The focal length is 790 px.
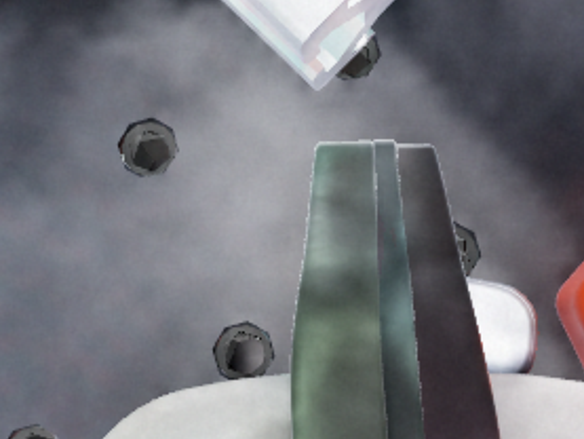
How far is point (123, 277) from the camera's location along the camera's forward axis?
9.0 cm

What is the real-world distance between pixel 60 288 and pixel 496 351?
0.159 ft

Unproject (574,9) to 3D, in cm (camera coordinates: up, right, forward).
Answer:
(2.4, 3.2, 8.8)

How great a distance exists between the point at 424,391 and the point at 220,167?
5.0cm

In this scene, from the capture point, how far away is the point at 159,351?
8.9 centimetres

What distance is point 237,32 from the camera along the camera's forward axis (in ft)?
0.297

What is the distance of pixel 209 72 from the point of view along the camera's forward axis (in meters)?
0.090

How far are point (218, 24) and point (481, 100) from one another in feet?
0.103

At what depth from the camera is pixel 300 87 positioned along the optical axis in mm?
90

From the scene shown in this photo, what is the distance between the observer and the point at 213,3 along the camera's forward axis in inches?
3.58

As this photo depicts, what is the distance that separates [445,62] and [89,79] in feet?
0.133

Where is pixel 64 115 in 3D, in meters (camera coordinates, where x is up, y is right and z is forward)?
(0.012, -0.026, 0.091)

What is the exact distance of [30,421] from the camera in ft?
0.293

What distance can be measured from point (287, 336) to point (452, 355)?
1.65 inches

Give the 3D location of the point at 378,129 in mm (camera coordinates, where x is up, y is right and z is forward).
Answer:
(10, 10, 89)

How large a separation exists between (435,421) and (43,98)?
65mm

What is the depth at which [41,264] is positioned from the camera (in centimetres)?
9.0

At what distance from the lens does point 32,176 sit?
0.298ft
